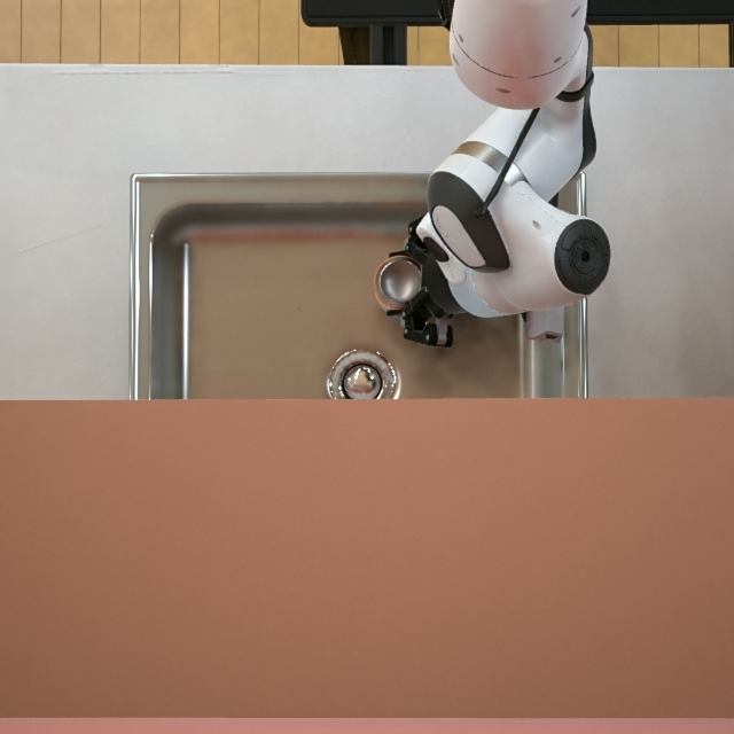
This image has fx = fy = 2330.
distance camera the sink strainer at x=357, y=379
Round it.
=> ~255 centimeters
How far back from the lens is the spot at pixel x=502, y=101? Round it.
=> ~196 centimeters
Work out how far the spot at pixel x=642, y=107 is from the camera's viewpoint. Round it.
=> ~245 centimeters
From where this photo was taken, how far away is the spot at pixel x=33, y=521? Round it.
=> ~149 centimeters
